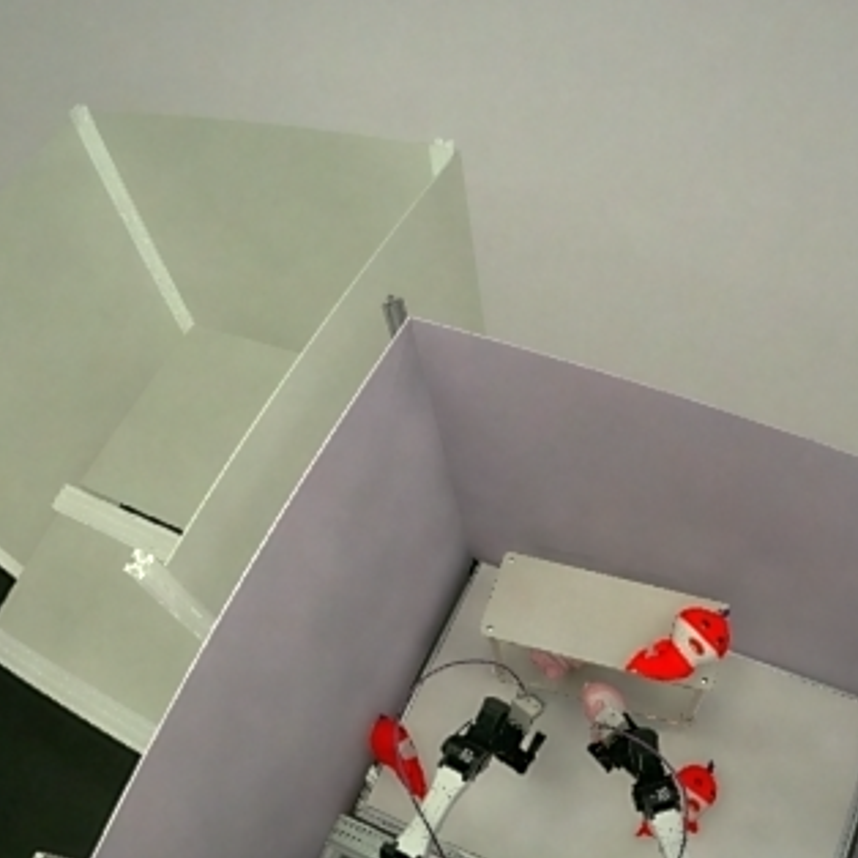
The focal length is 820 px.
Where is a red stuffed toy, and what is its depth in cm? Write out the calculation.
Position in the image: (706, 635)
Edges: (655, 680), (726, 609)
Apparent size = √((726 - 655)² + (680 - 609)²) = 100 px
Actual size ≈ 20.7 cm
Depth = focal length · actual size / apparent size = 820 · 20.7 / 100 = 169.7 cm
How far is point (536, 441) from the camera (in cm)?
156.8
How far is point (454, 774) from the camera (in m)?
1.45
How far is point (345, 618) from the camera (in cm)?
155.9
